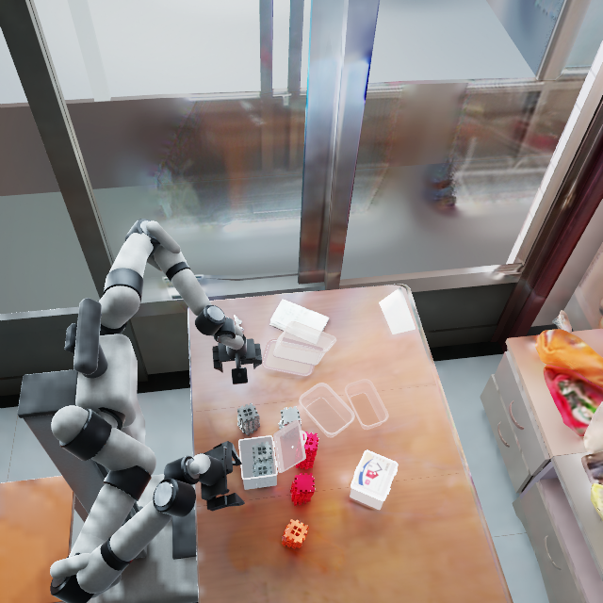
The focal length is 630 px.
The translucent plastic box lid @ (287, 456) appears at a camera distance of 1.78 metres.
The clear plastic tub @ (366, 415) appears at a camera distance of 1.98 metres.
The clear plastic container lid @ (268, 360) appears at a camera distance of 2.10 metres.
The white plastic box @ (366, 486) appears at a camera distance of 1.74 metres.
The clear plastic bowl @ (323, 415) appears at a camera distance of 1.97 metres.
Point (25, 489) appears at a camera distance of 2.13 metres.
